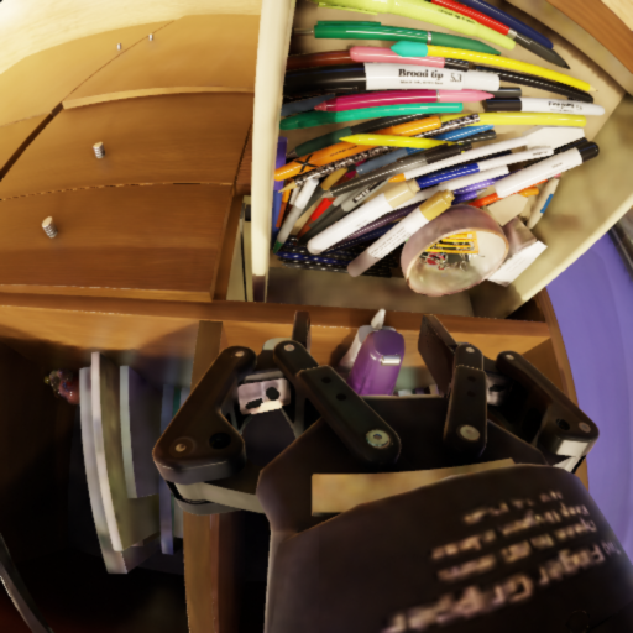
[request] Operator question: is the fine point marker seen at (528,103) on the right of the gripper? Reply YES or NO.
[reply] YES
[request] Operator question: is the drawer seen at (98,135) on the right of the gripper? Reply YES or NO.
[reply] NO
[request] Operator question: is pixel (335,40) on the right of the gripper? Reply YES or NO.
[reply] NO
